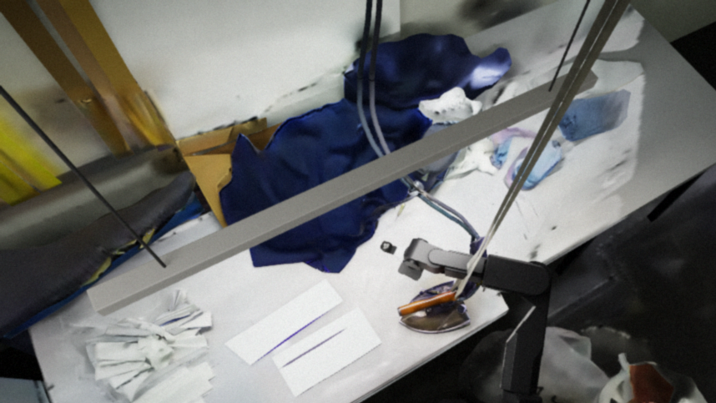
Operator: real length of the white fabric sheet near (339, 350), in meters?
Robot: 0.30 m
Operator: Width across the white fabric sheet near (339, 350), please. [meters]
Robot: 0.14 m
Operator: Figure out whether the reddish-brown packet near (645, 382) or the white fabric sheet near (339, 350) is nearer the camera.
Robot: the white fabric sheet
